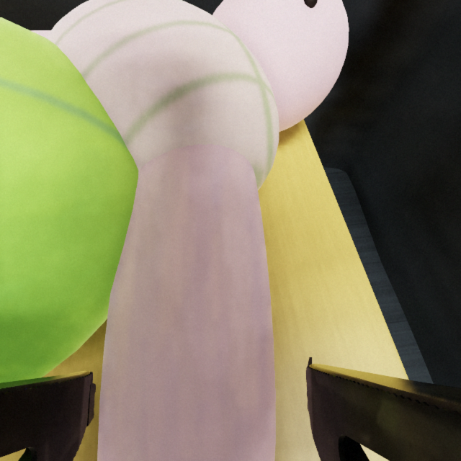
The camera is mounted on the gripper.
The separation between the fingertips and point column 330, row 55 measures 0.15 m.
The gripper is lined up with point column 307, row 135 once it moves 0.07 m to the right and 0.12 m up.
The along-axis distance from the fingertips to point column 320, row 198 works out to 0.08 m.
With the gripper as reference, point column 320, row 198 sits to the right.
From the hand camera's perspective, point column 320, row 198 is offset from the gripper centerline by 0.07 m up.
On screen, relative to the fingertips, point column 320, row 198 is higher.
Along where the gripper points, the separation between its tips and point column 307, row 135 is 0.10 m.
